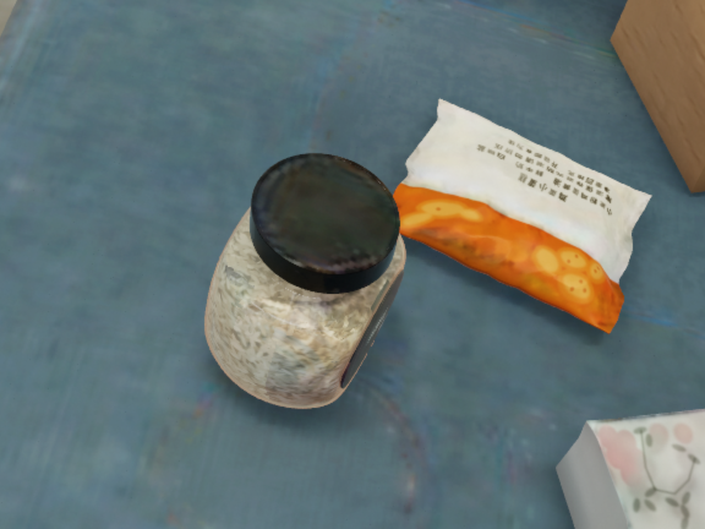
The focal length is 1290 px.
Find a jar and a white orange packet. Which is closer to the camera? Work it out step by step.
Jar: pixel (252, 337), depth ~ 54.3 cm
White orange packet: pixel (481, 190), depth ~ 66.6 cm
Depths: 54.3 < 66.6
Answer: jar
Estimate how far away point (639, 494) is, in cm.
55.4
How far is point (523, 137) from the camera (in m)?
0.705
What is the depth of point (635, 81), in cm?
76.9
